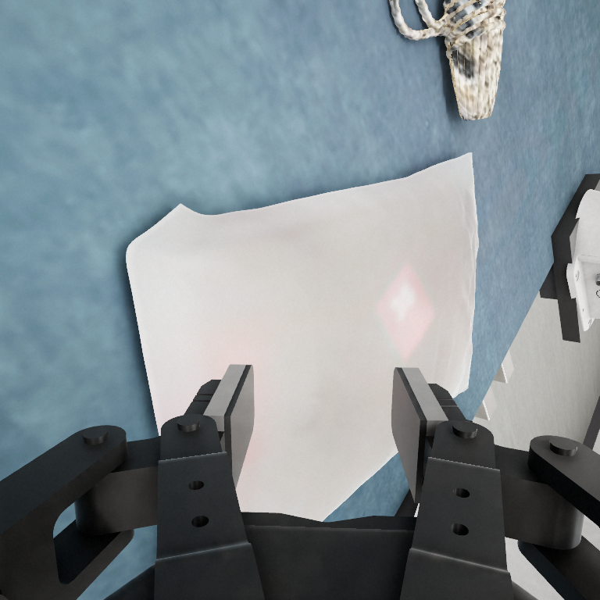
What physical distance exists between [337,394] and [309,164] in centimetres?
14.9

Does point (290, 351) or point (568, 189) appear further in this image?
point (568, 189)

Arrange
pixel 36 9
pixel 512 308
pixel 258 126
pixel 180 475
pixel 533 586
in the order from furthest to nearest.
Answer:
pixel 512 308
pixel 533 586
pixel 258 126
pixel 36 9
pixel 180 475

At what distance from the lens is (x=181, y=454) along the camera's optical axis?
0.323 ft

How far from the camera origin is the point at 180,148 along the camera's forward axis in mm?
255

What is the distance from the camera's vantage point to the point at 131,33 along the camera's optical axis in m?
0.229

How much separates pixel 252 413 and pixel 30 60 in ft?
0.554

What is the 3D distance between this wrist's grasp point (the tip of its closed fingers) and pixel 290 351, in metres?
0.117

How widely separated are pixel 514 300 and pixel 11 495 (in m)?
0.624

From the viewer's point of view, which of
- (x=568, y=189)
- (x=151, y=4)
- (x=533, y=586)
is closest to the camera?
(x=151, y=4)

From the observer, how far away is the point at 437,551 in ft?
0.217

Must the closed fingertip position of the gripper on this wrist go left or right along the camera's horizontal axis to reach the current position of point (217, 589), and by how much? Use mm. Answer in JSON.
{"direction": "left", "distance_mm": 16}

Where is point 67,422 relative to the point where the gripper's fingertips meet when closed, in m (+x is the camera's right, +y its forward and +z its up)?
(-0.114, 0.079, -0.026)

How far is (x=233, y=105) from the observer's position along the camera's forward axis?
276mm

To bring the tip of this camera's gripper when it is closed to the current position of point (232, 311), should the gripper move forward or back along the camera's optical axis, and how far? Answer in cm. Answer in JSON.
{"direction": "forward", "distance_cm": 9.7}

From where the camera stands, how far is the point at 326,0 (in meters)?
0.319

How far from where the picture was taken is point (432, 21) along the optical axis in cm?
39.6

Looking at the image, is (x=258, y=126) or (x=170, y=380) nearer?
(x=170, y=380)

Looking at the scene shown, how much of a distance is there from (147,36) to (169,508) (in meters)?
0.230

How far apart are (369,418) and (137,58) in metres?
0.242

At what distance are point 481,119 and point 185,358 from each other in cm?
40.7

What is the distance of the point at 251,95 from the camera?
0.284m

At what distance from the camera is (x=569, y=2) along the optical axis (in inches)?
25.11

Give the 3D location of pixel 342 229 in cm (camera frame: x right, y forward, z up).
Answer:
(2.5, 29.5, 4.2)

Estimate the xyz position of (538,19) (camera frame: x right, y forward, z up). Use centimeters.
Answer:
(27.5, 57.3, 32.3)

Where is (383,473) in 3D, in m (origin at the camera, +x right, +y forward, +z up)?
(0.074, 0.440, -0.154)

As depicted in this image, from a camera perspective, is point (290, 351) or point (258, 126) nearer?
point (290, 351)
